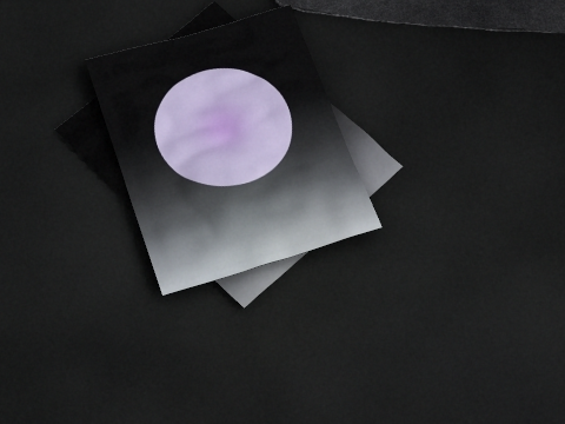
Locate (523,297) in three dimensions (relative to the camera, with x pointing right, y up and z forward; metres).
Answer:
(0.134, -0.048, 0.808)

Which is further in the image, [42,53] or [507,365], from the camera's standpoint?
[42,53]

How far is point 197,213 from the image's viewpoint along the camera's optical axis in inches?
32.15

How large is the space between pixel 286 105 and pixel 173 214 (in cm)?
9.5

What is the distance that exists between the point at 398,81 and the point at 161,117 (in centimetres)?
14.4

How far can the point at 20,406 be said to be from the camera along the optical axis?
2.536ft

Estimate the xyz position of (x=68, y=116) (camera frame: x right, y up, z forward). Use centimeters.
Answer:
(-12.5, 5.6, 85.3)

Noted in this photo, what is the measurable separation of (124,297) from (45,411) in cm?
7.6

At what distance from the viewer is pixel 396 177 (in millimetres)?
840

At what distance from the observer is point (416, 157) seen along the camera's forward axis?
84.6cm

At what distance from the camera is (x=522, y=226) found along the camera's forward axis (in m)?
0.828

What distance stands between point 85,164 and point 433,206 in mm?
202

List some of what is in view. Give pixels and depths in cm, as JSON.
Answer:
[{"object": "flat packet", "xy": [94, 138], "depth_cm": 84.2}]

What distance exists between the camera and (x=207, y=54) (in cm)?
86.4

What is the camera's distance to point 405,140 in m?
0.851

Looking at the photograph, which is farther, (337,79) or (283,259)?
(337,79)

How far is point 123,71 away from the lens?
0.855 m
